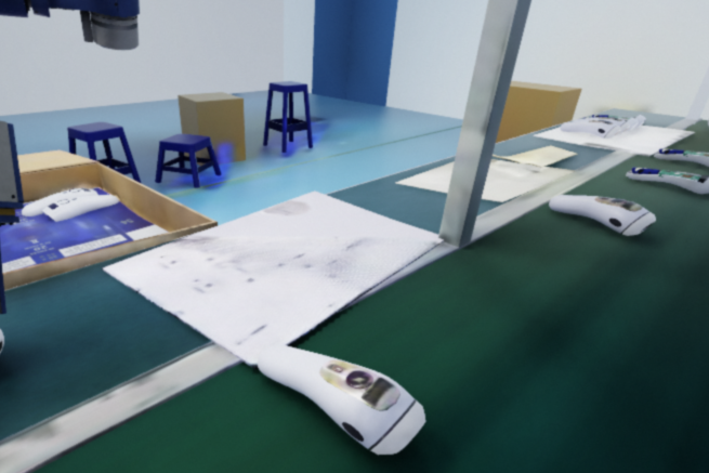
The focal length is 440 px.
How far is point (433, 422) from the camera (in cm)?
44.3
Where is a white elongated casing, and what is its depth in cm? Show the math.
Pixel: (67, 206)
Edges: (45, 214), (115, 196)
Apparent span = sqrt((115 - 45)^2 + (214 - 196)^2) = 72 px
Physical span ≈ 16.8 cm
Depth = focal length * physical span / apparent span = 440 * 16.8 / 72 = 102.7 cm
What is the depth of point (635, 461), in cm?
40.8
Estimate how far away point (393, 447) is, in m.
0.378
